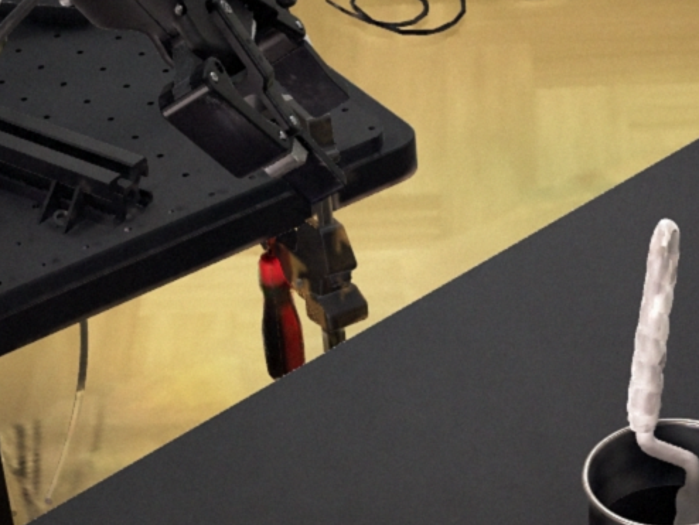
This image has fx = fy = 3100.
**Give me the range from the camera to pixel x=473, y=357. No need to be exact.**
1.9 m.

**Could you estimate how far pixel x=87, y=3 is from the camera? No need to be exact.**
1.3 m.

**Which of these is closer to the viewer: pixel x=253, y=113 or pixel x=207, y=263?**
Pixel x=253, y=113.

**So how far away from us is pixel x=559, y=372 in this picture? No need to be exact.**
1.9 m.

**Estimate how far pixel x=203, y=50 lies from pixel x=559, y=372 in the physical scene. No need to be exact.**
0.6 m.

